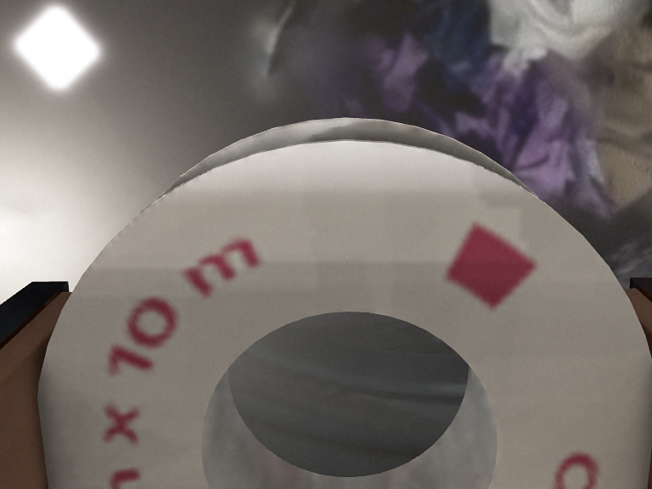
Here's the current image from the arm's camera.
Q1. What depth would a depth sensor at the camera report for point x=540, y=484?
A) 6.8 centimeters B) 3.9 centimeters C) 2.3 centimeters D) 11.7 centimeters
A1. A

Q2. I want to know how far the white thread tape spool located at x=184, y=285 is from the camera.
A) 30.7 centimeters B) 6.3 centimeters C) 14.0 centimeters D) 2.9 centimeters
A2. B

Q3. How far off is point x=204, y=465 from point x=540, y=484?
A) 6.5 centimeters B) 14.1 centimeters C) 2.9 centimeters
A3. C

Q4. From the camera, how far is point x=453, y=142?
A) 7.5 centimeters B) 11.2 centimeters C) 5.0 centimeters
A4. A

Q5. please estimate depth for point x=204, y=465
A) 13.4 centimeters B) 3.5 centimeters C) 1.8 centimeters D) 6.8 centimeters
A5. D

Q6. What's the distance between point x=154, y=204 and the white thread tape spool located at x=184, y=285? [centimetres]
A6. 0.7 centimeters

